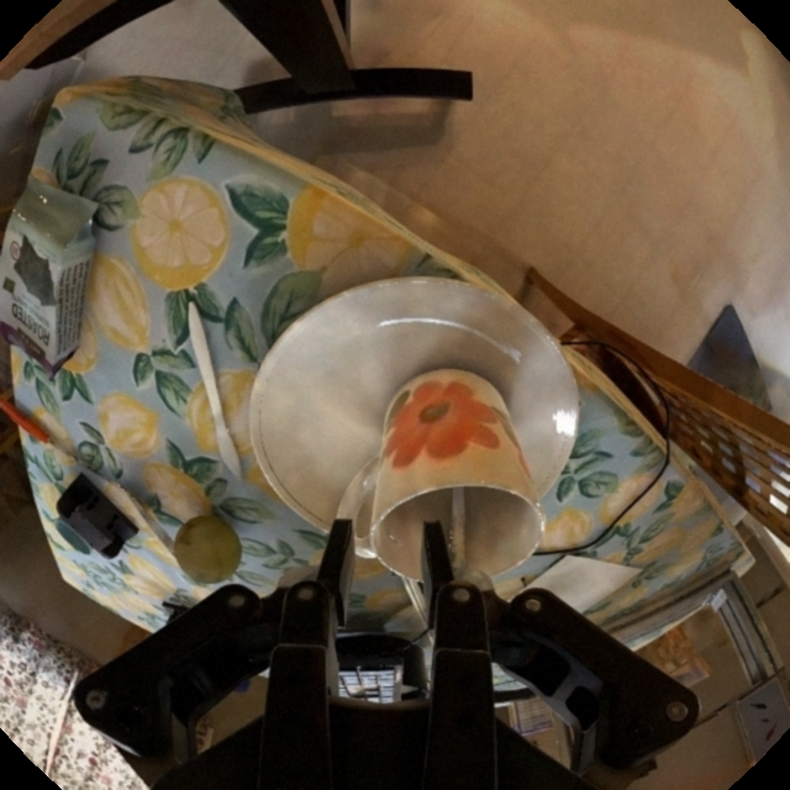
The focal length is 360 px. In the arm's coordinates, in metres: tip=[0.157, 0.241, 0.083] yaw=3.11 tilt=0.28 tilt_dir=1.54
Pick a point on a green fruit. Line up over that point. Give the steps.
Green fruit: at (215, 554)
Going straight down, the gripper lands at: (388, 508)
Gap right in the picture ≈ -0.153 m
Gap up in the picture ≈ -0.138 m
Picture right, in the arm's axes = (cos(yaw), sin(yaw)) = (cos(3.11), sin(3.11)) = (-1.000, 0.032)
Picture up, in the arm's axes = (-sin(yaw), cos(yaw)) = (-0.032, -1.000)
Move = gap right · picture right + gap up · picture up = -0.153 · (-1.000, 0.032) + (-0.138) · (-0.032, -1.000) = (0.157, 0.133) m
Target = tip + move = (0.157, 0.241) + (0.157, 0.133) = (0.314, 0.374) m
Length of the move = √(0.157² + 0.133²) = 0.206 m
Lined up to begin with (within 0.02 m)? 0.206 ≥ 0.02, so no
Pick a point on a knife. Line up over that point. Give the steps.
Knife: at (196, 341)
Going straight down, the gripper lands at: (388, 508)
Gap right in the picture ≈ -0.132 m
Gap up in the picture ≈ 0.036 m
Picture right, in the arm's axes = (cos(yaw), sin(yaw)) = (cos(3.11), sin(3.11)) = (-1.000, 0.032)
Picture up, in the arm's axes = (-sin(yaw), cos(yaw)) = (-0.032, -1.000)
Move = gap right · picture right + gap up · picture up = -0.132 · (-1.000, 0.032) + 0.036 · (-0.032, -1.000) = (0.131, -0.040) m
Target = tip + move = (0.157, 0.241) + (0.131, -0.040) = (0.288, 0.201) m
Length of the move = √(0.131² + (-0.040)²) = 0.137 m
Lined up to begin with (within 0.02 m)? 0.137 ≥ 0.02, so no
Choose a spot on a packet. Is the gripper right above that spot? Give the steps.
Packet: at (57, 299)
Going straight down, the gripper lands at: (388, 508)
Gap right in the picture ≈ -0.228 m
Gap up in the picture ≈ 0.089 m
Picture right, in the arm's axes = (cos(yaw), sin(yaw)) = (cos(3.11), sin(3.11)) = (-1.000, 0.032)
Picture up, in the arm's axes = (-sin(yaw), cos(yaw)) = (-0.032, -1.000)
Move = gap right · picture right + gap up · picture up = -0.228 · (-1.000, 0.032) + 0.089 · (-0.032, -1.000) = (0.225, -0.096) m
Target = tip + move = (0.157, 0.241) + (0.225, -0.096) = (0.382, 0.145) m
Length of the move = √(0.225² + (-0.096)²) = 0.245 m
Lined up (within 0.02 m)? 0.245 ≥ 0.02, so no
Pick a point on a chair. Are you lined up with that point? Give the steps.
Chair: at (778, 435)
Going straight down, the gripper lands at: (388, 508)
Gap right in the picture ≈ 0.384 m
Gap up in the picture ≈ -0.025 m (measured parallel to the ground, though from here the point appears above the landing spot)
Picture right, in the arm's axes = (cos(yaw), sin(yaw)) = (cos(3.11), sin(3.11)) = (-1.000, 0.032)
Picture up, in the arm's axes = (-sin(yaw), cos(yaw)) = (-0.032, -1.000)
Move = gap right · picture right + gap up · picture up = 0.384 · (-1.000, 0.032) + (-0.025) · (-0.032, -1.000) = (-0.383, 0.037) m
Target = tip + move = (0.157, 0.241) + (-0.383, 0.037) = (-0.226, 0.278) m
Length of the move = √((-0.383)² + 0.037²) = 0.385 m
Lined up (within 0.02 m)? 0.385 ≥ 0.02, so no
